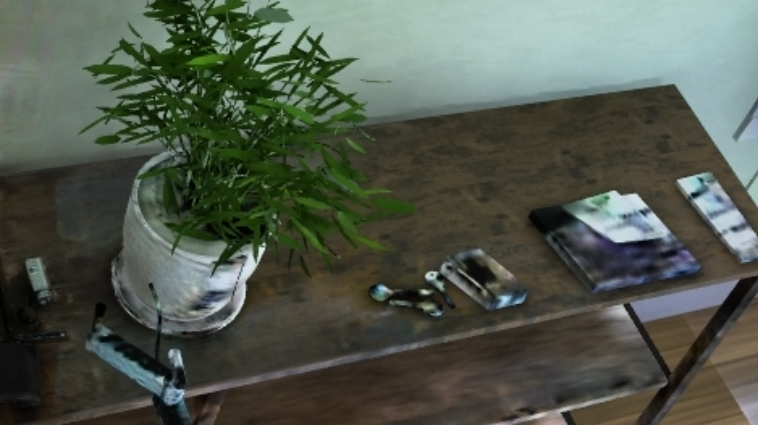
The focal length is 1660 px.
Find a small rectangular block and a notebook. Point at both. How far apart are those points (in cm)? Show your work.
Small rectangular block: at (505, 286), depth ≈ 217.6 cm
Notebook: at (603, 275), depth ≈ 226.2 cm
Offset in the image plane ≈ 13.9 cm
Depth offset = 226.2 − 217.6 = 8.6 cm
Straight-line distance = √(offset in the image plane² + depth offset²) = √(13.9² + 8.6²) = 16.3 cm
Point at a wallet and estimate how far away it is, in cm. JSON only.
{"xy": [18, 366], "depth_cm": 187.8}
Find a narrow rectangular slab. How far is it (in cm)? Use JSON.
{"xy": [729, 215], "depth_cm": 243.3}
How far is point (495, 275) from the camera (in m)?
2.183
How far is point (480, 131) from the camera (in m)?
2.401
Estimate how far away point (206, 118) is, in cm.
175.1
